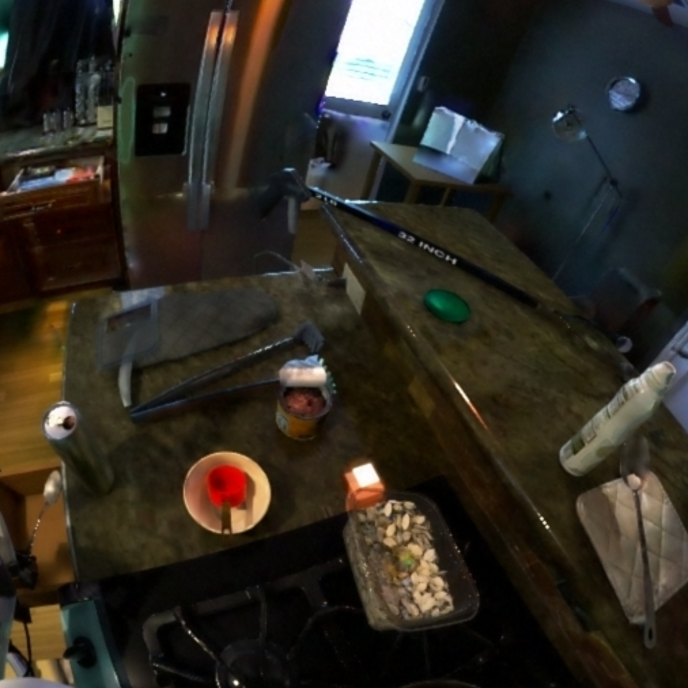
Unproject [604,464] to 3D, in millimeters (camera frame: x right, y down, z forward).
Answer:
(378, 181, 465)

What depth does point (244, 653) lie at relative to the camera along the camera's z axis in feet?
1.163

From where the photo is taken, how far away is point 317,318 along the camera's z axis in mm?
821

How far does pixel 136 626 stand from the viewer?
35.9 cm

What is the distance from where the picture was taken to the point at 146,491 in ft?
1.621

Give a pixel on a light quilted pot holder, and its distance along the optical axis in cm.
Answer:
(624, 566), 33.8 cm

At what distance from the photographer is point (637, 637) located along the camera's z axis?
10.81 inches

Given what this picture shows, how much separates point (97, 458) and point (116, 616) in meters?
0.206

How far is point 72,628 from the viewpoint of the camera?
34.5 cm

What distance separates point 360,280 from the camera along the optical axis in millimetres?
834

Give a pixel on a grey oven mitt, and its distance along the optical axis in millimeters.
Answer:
[237, 313], 736 millimeters

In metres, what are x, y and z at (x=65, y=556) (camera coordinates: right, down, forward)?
(-0.533, 0.374, 0.524)

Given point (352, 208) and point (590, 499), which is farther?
point (352, 208)

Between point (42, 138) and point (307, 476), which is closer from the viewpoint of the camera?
point (307, 476)

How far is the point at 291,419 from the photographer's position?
57.8cm

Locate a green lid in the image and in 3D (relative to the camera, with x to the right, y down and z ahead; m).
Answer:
(457, 313), at (0.192, -0.053, 0.643)

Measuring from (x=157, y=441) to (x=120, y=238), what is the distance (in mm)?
1573

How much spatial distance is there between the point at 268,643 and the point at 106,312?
2.169ft

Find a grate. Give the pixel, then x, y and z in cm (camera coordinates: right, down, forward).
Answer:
[360,681], at (-0.1, 38.1, 32.8)

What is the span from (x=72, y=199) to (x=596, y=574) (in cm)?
187.2

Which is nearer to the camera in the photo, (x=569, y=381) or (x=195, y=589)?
(x=195, y=589)
